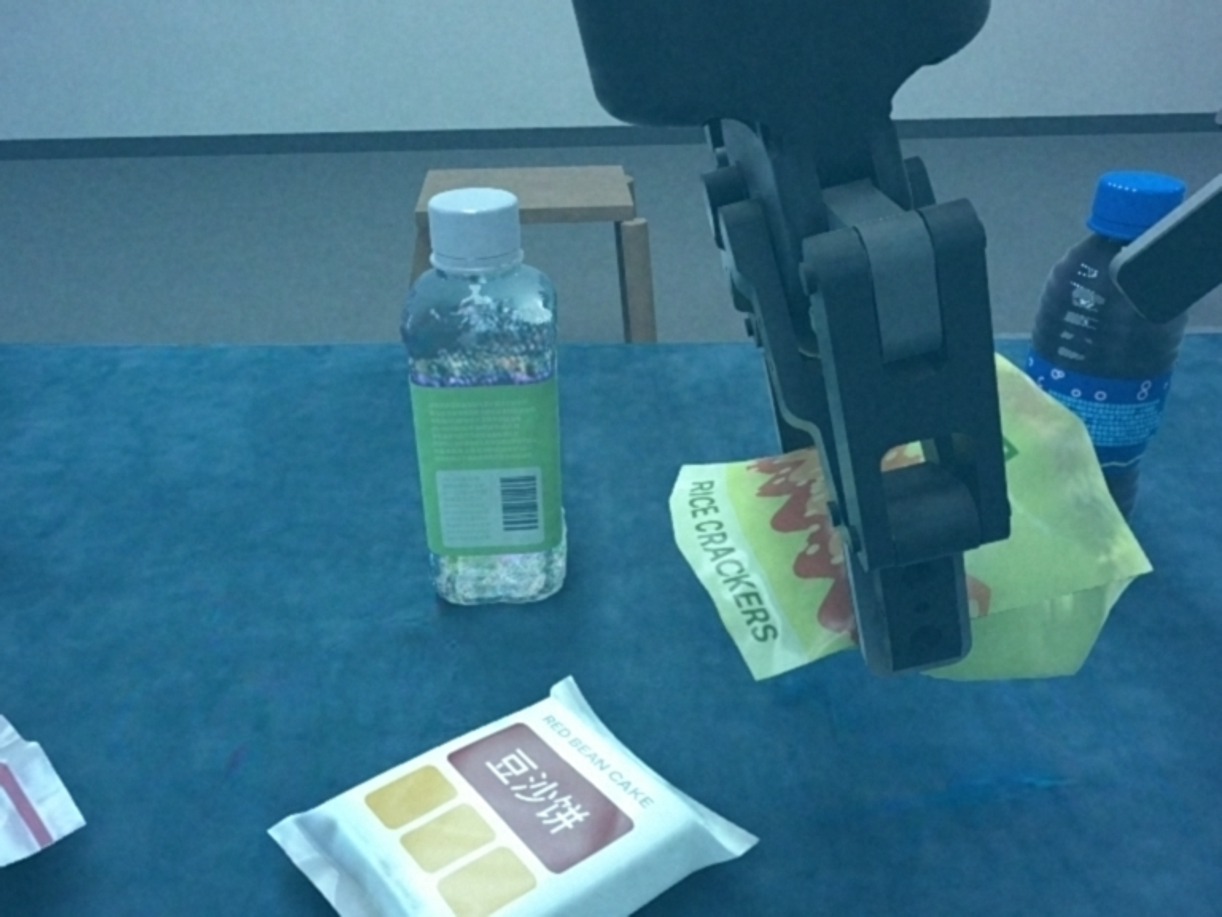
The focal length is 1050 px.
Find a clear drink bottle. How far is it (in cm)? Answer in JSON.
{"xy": [487, 526], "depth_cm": 41.7}
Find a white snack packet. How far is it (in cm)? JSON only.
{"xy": [603, 842], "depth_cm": 29.7}
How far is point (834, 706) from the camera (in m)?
0.386
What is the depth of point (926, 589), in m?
0.201
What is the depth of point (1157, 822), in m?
0.338
